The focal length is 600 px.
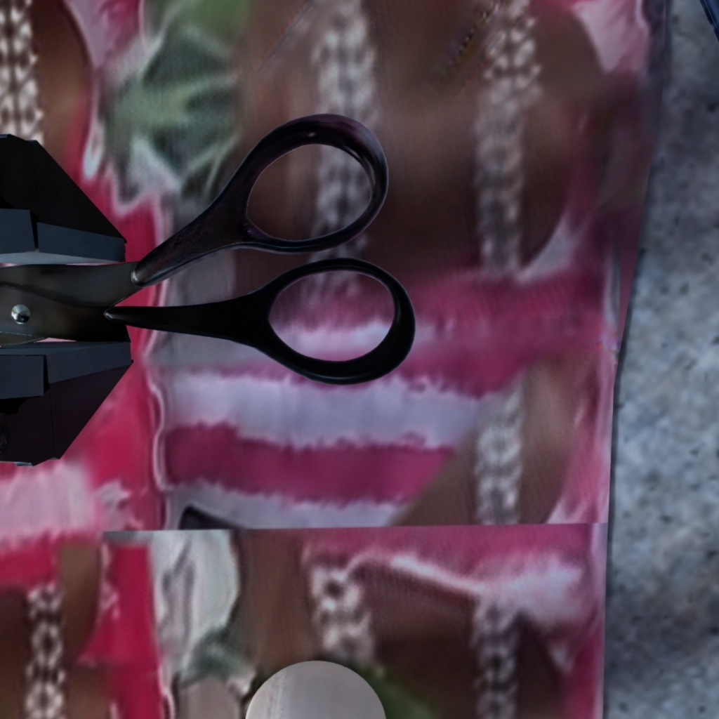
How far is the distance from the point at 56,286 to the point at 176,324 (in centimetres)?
3.4

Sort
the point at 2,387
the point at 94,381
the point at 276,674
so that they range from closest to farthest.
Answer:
the point at 2,387, the point at 94,381, the point at 276,674

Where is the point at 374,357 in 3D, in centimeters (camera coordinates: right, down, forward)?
(0.4, 0.0, 15.4)

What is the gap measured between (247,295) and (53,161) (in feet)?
0.17

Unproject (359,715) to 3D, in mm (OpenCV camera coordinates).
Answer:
(0, 104, 176)

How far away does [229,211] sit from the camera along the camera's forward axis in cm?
15.0

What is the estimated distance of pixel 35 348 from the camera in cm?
14.0

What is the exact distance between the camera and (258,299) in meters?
0.15

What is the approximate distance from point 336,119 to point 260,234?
0.03 metres

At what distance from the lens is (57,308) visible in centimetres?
15.5

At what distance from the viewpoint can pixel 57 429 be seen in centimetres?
12.7

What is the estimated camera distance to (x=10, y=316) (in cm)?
15.6

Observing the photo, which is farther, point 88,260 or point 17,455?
point 88,260

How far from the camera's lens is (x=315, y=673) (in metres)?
0.19

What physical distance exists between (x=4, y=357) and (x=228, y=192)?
66 millimetres

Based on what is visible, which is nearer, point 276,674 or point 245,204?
point 245,204

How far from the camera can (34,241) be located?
121mm

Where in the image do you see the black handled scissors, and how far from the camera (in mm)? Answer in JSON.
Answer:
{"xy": [66, 289], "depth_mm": 156}
